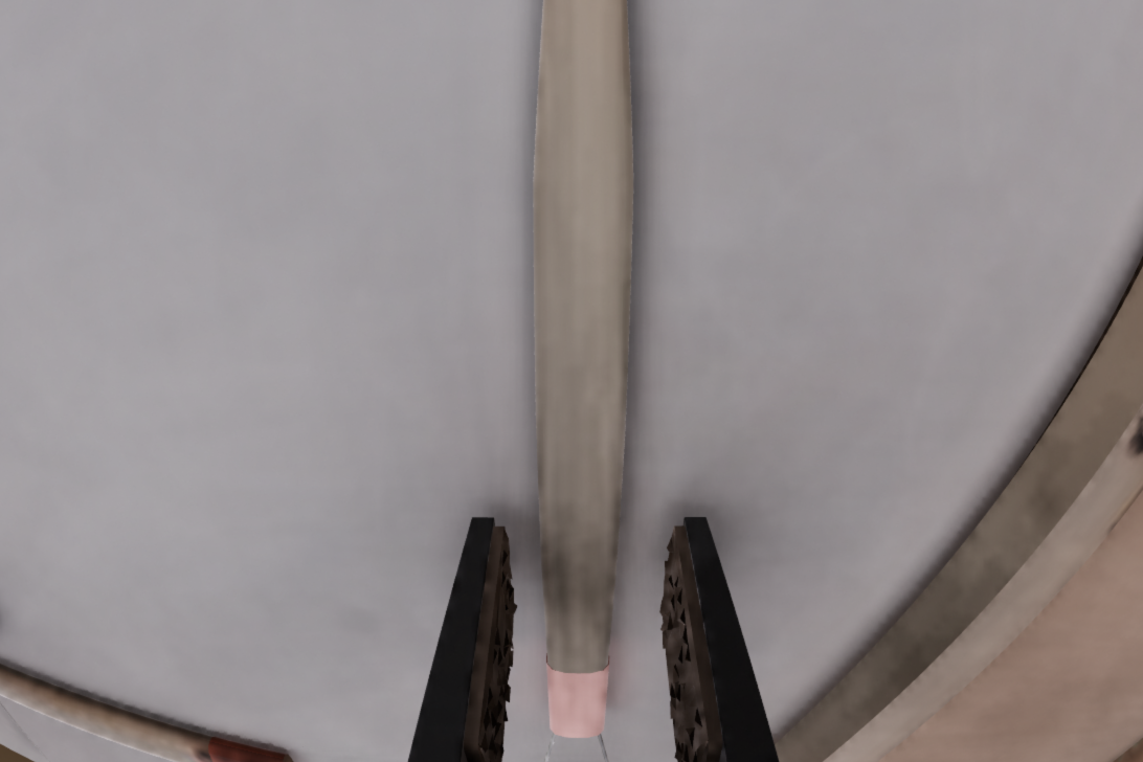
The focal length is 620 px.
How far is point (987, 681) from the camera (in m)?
0.160
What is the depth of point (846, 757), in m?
0.148
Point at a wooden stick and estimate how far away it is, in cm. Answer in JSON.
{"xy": [587, 500], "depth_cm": 10.7}
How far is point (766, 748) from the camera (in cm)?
7.4
